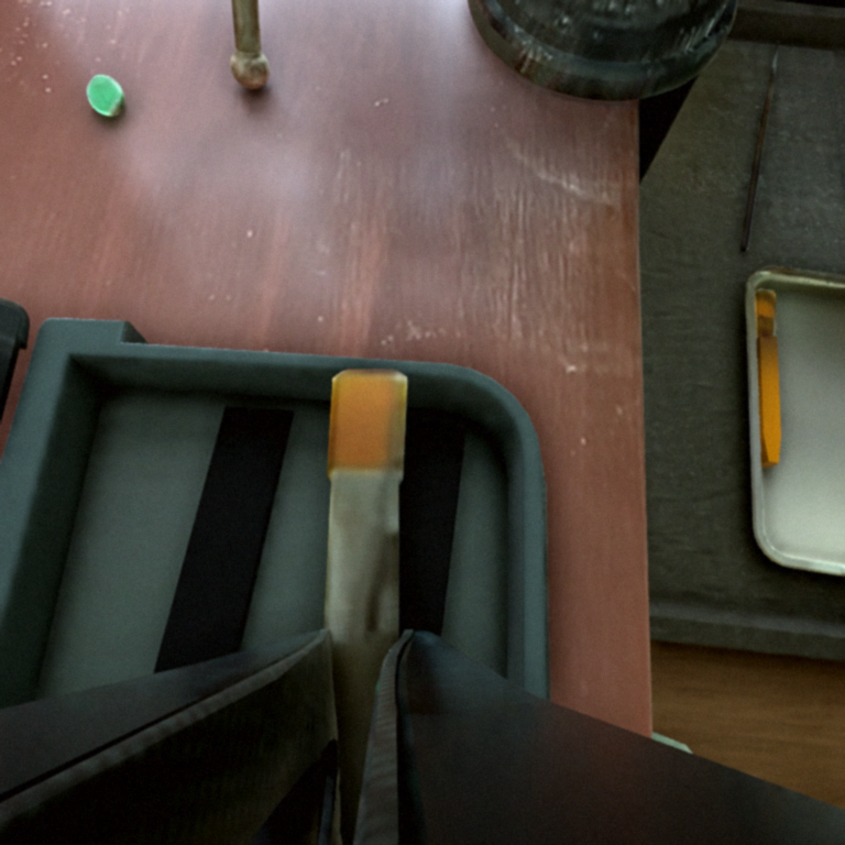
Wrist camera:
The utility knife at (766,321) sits 0.305 m from the gripper's fingertips.
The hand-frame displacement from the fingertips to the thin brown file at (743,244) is 0.177 m to the right, 0.087 m up and 0.274 m forward.
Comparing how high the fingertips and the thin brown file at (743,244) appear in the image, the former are lower.
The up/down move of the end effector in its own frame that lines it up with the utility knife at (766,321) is 0.046 m up.
